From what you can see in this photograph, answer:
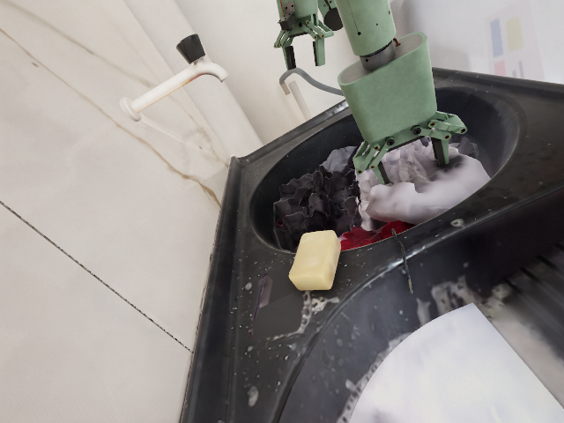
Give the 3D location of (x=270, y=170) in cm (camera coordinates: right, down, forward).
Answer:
(-2.7, -10.0, 69.6)

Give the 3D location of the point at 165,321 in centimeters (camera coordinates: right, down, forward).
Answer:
(-11.7, 11.0, 28.5)

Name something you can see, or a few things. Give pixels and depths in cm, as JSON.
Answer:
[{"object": "white tap", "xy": [190, 73], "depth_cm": 40.3}, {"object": "drain pipe", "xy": [300, 100], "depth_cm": 144.9}, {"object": "yellow soap bar", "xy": [308, 266], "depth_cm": 32.3}]

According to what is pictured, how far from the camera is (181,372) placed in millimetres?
272

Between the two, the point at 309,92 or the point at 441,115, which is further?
the point at 309,92

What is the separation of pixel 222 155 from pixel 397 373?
0.617 meters

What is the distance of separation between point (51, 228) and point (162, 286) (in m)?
0.119

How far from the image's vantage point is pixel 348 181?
0.536 m

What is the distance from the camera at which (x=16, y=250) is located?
19.2 cm

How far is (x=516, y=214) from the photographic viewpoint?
29.0 centimetres

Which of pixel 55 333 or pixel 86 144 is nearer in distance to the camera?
pixel 55 333

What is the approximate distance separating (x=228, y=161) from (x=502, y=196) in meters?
0.620

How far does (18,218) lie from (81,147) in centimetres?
11.7

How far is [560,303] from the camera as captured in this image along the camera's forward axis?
0.269m

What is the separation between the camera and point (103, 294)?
23.6cm

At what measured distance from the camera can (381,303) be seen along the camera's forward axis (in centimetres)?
31.5

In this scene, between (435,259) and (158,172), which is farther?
(158,172)

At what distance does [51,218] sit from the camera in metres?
0.226
